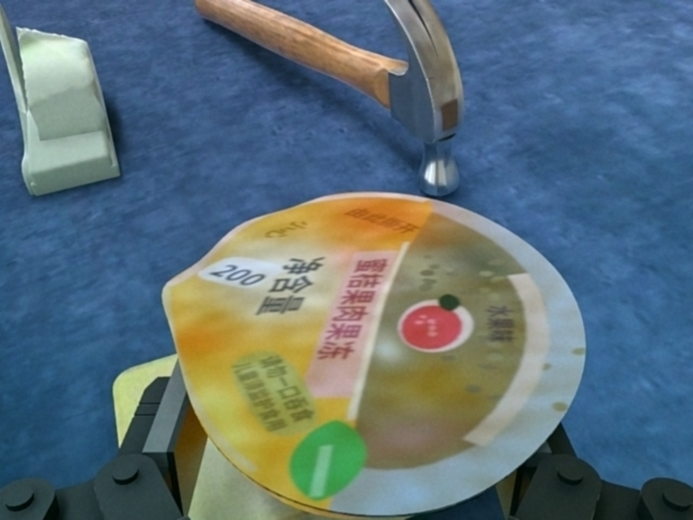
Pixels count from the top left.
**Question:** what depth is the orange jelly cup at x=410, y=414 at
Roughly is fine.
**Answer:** I'd estimate 0.13 m.

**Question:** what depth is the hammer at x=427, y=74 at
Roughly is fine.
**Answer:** I'd estimate 0.29 m.

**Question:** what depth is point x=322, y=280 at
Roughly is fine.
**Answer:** I'd estimate 0.16 m.

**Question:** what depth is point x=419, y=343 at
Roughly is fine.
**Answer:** I'd estimate 0.15 m.

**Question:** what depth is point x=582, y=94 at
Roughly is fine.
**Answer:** I'd estimate 0.40 m.

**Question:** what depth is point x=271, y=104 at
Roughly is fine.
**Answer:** I'd estimate 0.40 m.

